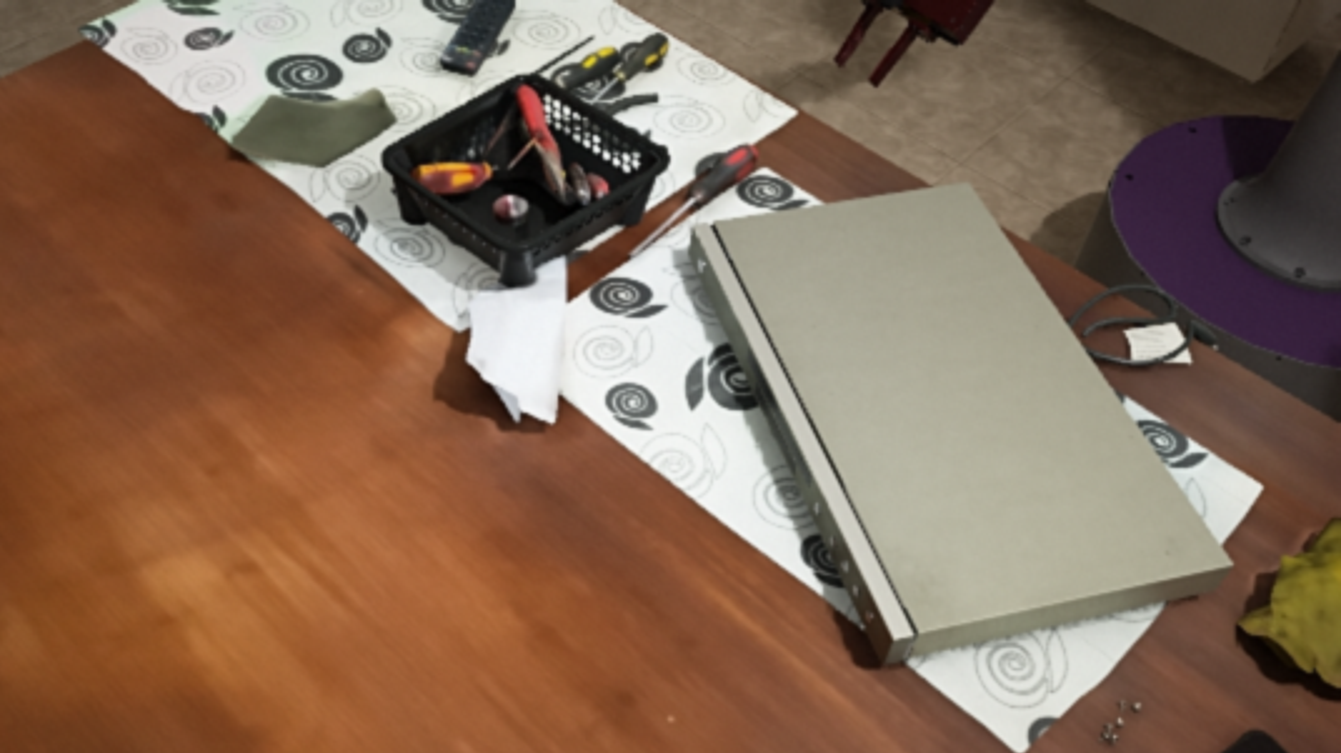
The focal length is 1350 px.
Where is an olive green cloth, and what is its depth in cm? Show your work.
Pixel: (318, 133)
Edges: (233, 136), (394, 124)
Apparent size = sqrt((394 - 233)**2 + (136 - 124)**2) = 161 px
Physical size ~ 15.5 cm
Distance = focal length * physical size / apparent size = 1350 * 15.5 / 161 = 130.0 cm
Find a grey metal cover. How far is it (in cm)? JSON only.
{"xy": [996, 441], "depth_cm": 102.5}
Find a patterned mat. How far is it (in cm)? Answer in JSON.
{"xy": [664, 358], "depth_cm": 112.8}
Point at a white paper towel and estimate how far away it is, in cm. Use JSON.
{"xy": [531, 368], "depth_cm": 106.6}
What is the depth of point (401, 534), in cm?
101.2
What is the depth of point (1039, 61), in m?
2.776
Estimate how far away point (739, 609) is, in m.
0.977
